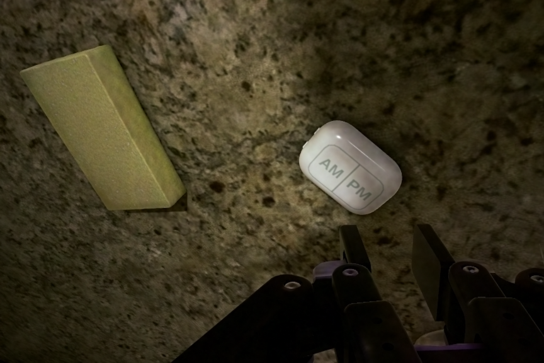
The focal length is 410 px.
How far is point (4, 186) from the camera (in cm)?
38.6
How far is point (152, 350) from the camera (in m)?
0.483
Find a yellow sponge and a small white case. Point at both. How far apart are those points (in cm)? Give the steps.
Yellow sponge: pixel (101, 106), depth ≈ 26.3 cm
Small white case: pixel (345, 155), depth ≈ 22.9 cm
Difference across the image ≈ 16.0 cm
Depth difference = 26.3 − 22.9 = 3.4 cm
Distance = √(difference across the image² + depth difference²) = √(16.0² + 3.4²) = 16.4 cm
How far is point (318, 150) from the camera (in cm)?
23.3
